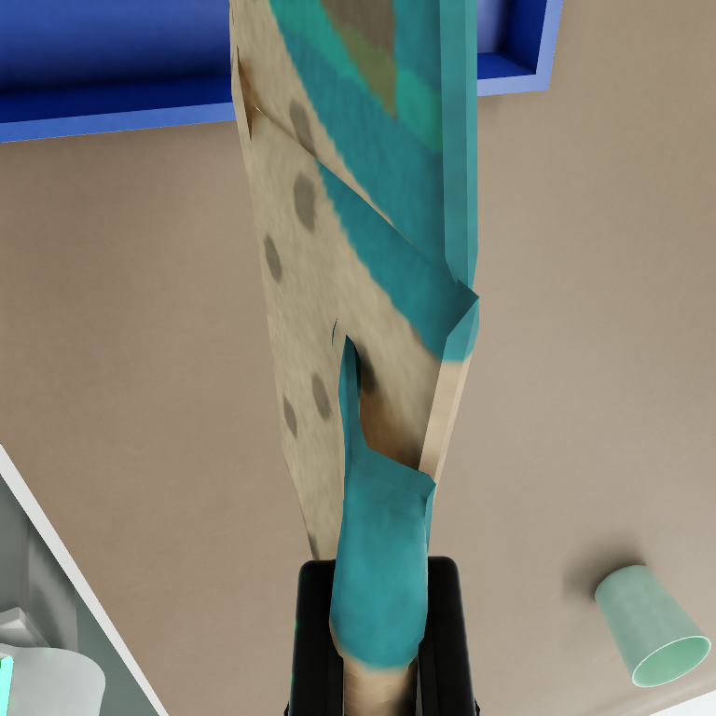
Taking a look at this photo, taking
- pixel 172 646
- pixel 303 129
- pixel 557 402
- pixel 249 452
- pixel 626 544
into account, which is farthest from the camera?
pixel 626 544

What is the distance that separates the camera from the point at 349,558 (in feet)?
0.326

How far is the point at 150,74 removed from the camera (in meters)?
0.363

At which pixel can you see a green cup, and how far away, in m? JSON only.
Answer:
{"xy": [667, 635], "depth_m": 0.692}

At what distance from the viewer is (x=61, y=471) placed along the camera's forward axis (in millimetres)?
493

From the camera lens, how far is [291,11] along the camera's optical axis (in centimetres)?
10.8

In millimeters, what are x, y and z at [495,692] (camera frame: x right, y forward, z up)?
(142, 838, -345)

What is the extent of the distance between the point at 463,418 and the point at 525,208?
16.2 centimetres

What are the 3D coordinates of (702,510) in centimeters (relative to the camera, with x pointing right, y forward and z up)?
(31.4, 73.9, -13.9)

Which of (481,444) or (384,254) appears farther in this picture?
(481,444)

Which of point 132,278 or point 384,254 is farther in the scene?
point 132,278

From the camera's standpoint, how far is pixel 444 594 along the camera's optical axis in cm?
10.5

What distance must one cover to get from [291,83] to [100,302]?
1.122 ft

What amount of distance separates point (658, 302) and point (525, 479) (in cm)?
17.1

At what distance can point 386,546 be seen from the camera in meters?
0.099

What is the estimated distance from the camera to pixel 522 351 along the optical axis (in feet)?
1.791

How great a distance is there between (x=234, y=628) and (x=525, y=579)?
0.854 ft

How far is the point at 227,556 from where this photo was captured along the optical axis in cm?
58.5
